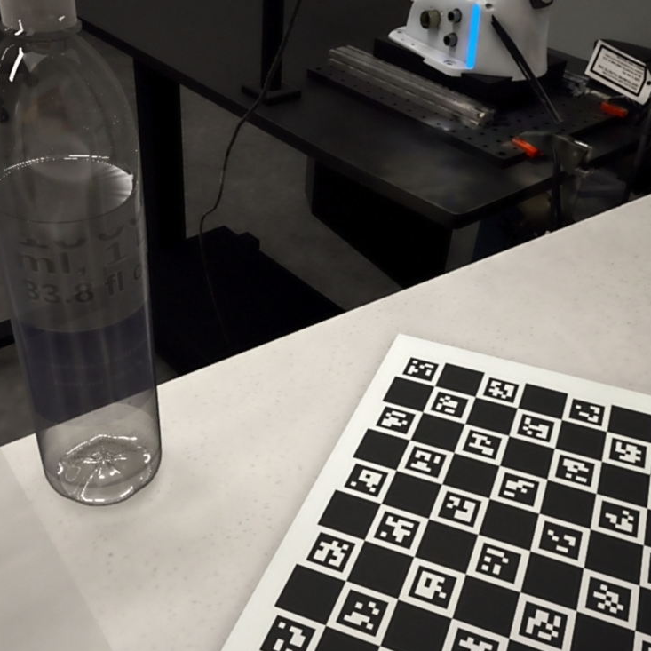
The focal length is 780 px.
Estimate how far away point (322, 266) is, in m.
2.28
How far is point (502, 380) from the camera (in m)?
0.57
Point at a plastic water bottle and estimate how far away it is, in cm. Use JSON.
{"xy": [75, 308], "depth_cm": 37.2}
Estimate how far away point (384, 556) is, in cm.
44.5
